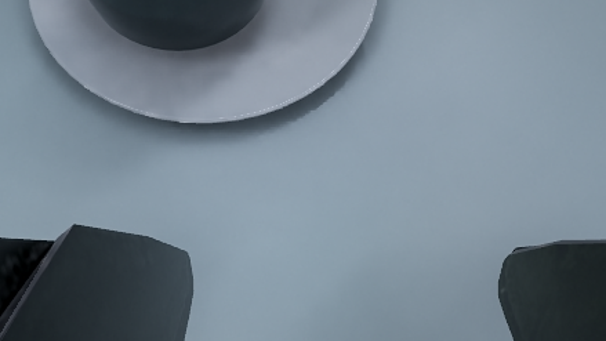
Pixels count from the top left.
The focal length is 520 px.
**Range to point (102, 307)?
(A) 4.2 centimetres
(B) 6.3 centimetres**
(B) 6.3 centimetres

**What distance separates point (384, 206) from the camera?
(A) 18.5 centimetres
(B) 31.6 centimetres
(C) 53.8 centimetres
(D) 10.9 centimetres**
(A) 18.5 centimetres

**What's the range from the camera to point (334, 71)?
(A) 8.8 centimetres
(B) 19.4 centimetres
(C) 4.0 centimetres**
(B) 19.4 centimetres

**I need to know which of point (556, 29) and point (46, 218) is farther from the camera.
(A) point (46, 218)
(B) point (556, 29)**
(B) point (556, 29)

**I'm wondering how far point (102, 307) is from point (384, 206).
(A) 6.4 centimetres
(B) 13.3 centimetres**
(B) 13.3 centimetres

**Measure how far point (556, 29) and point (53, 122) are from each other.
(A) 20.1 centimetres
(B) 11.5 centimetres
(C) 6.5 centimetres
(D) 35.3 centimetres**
(A) 20.1 centimetres

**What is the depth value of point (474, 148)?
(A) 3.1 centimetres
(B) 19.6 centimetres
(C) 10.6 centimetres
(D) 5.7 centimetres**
(B) 19.6 centimetres

